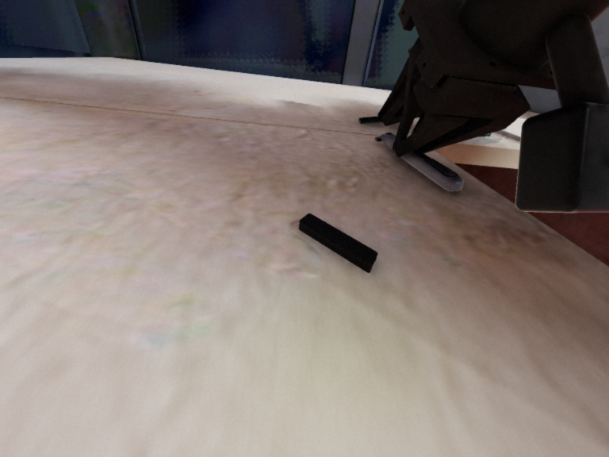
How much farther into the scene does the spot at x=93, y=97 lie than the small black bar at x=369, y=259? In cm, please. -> Something like 20.5 cm.
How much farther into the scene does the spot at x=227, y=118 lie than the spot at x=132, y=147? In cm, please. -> Something like 10.5 cm.
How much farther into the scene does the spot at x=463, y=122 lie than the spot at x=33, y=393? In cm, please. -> Something like 9.8 cm.
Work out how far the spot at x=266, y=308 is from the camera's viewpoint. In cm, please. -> 7.9 cm from the camera.
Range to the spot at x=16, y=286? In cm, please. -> It's roughly 7.7 cm from the lens.
